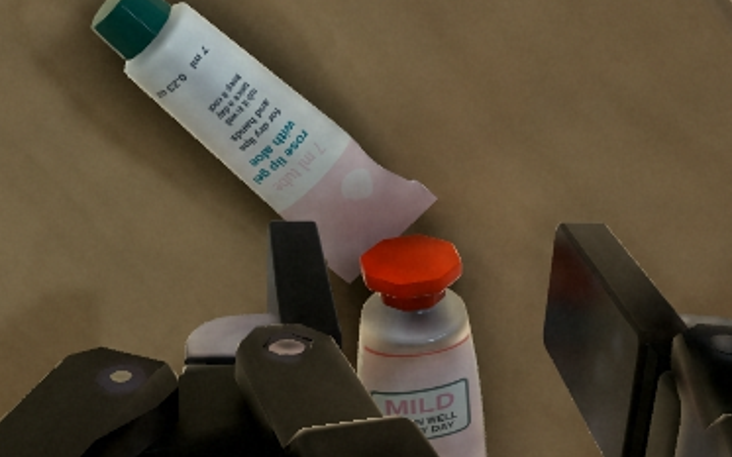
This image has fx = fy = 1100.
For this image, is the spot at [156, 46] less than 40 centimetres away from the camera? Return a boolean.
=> true
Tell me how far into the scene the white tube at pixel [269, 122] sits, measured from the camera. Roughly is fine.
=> The camera is 19 centimetres from the white tube at pixel [269, 122].
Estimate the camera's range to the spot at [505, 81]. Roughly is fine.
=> I'd say 20 centimetres.
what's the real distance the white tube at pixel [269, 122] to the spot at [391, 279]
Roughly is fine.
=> ~3 centimetres
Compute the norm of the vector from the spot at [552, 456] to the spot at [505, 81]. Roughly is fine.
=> The distance is about 8 centimetres.
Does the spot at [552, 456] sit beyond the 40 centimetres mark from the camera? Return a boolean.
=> false
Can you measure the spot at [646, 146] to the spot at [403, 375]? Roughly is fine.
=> Around 6 centimetres, point to point.
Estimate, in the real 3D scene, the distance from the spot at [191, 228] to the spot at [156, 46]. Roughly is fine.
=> It's about 4 centimetres.
